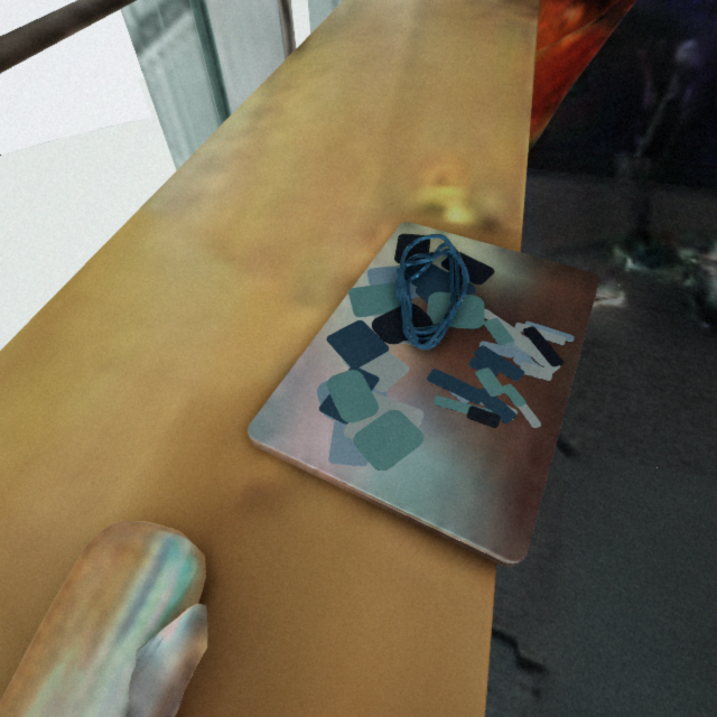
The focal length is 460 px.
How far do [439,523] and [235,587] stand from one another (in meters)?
0.140

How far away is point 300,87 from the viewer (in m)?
0.797

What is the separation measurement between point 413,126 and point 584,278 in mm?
390

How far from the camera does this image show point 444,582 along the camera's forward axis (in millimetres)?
298

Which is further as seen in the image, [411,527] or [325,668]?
[411,527]

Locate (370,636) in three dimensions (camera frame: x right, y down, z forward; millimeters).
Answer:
(7, 169, 280)

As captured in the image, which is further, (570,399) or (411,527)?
(570,399)

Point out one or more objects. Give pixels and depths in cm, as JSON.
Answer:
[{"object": "laptop", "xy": [492, 404], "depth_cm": 36.6}]

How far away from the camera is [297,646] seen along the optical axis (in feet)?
0.910

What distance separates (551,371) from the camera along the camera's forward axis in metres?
0.386

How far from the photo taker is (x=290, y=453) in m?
0.343

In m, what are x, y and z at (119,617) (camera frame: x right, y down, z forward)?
(-0.123, 0.134, 0.237)

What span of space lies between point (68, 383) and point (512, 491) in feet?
1.243

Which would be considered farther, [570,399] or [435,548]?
[570,399]

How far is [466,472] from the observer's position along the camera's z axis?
1.085ft

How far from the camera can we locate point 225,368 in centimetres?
41.3

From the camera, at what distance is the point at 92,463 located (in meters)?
0.356

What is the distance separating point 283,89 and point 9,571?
2.582 ft
